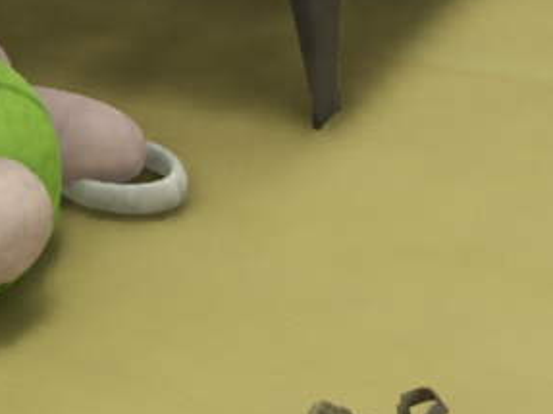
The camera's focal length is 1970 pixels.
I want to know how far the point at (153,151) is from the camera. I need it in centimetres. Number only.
89.7

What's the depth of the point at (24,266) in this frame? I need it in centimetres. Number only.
79.7

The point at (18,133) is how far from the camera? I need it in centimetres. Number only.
81.5

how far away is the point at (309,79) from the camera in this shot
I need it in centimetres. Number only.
91.0

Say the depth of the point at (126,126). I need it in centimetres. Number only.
88.1

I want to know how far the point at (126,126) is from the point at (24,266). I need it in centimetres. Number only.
10.9

